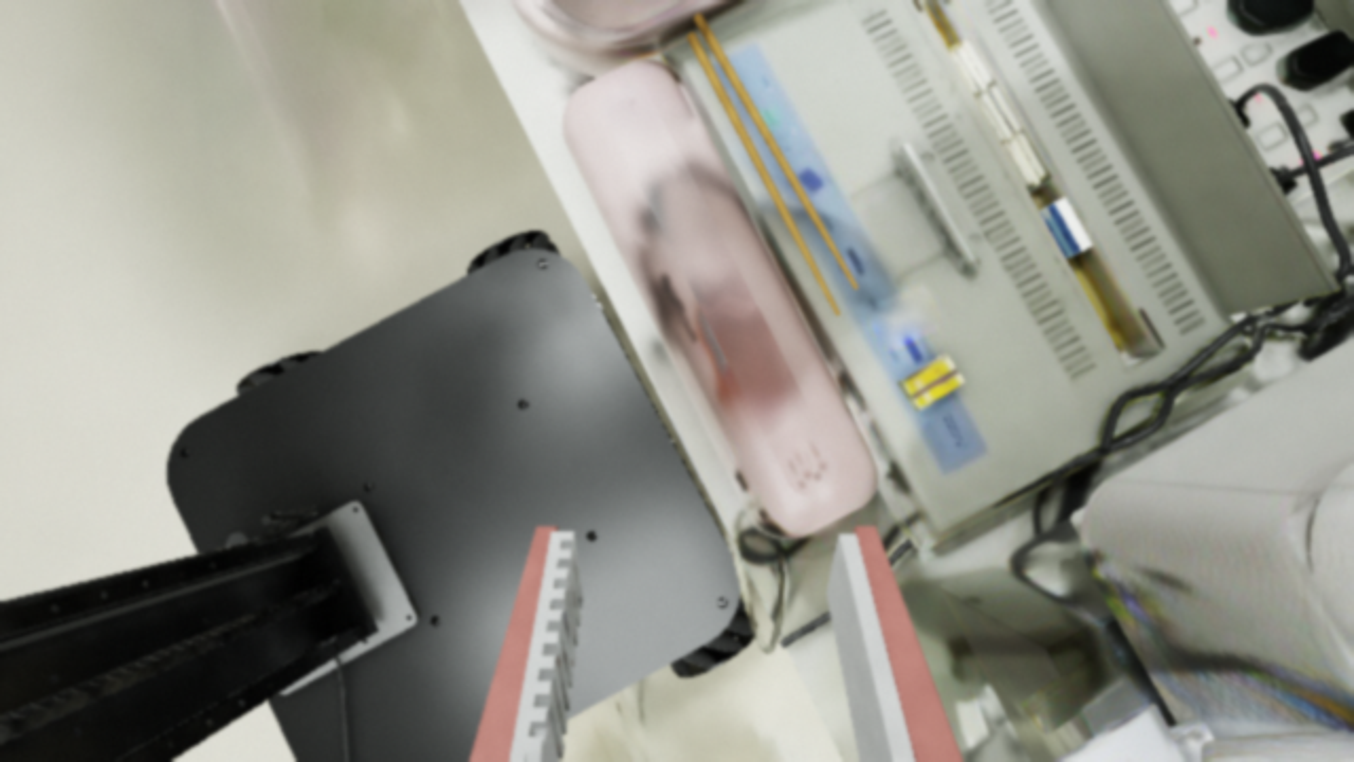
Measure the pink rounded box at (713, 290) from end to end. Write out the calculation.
True size: about 32.7 cm
Endpoints: (605, 74), (829, 522)
Apparent size = sqrt((829 - 605)^2 + (522 - 74)^2) = 501 px
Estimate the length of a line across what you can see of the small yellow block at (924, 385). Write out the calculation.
True size: about 3.7 cm
Endpoints: (907, 397), (954, 366)
Apparent size = sqrt((954 - 907)^2 + (397 - 366)^2) = 56 px
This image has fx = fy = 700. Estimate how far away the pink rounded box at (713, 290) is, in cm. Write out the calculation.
Distance = focal length * true size / apparent size = 700 * 32.7 / 501 = 45.7 cm
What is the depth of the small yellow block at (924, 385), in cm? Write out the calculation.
Distance = focal length * true size / apparent size = 700 * 3.7 / 56 = 46.2 cm
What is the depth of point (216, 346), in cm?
120.8
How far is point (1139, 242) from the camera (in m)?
0.465
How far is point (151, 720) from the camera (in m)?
0.540
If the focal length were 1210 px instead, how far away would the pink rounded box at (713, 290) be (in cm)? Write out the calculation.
Distance = focal length * true size / apparent size = 1210 * 32.7 / 501 = 79.0 cm
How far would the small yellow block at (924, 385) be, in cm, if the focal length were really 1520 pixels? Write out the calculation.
Distance = focal length * true size / apparent size = 1520 * 3.7 / 56 = 100.4 cm
